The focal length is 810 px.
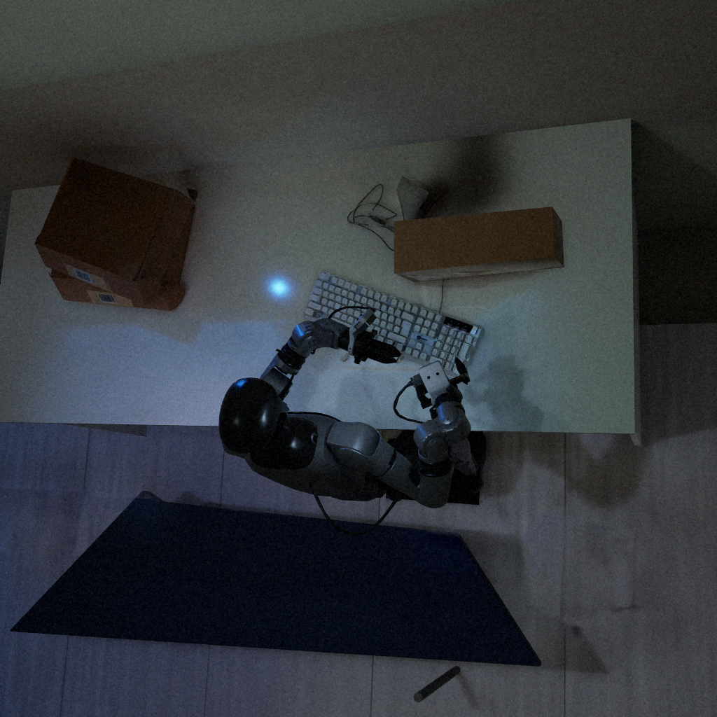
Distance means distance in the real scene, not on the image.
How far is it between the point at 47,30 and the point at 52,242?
0.682 m

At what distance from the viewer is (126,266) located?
81.63 inches

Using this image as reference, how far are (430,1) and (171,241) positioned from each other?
0.958 metres

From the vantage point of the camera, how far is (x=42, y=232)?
2194 mm

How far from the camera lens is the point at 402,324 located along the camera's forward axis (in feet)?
6.376

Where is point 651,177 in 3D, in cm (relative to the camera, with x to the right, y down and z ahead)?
(78.6, -48.6, 218.7)

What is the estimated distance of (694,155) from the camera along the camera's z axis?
204.0 cm

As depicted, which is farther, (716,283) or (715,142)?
(716,283)

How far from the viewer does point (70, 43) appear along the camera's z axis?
1.665 metres

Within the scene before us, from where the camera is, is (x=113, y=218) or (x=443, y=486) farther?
(x=113, y=218)

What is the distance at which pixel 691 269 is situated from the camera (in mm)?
2512

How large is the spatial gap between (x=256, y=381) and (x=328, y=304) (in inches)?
21.03

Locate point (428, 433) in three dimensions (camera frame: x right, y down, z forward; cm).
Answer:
(13.6, 14.6, 157.5)

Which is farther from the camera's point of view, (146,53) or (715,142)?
(715,142)

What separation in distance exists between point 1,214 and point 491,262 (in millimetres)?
1796

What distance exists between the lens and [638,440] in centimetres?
227.1

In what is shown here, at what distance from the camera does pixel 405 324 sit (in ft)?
6.363
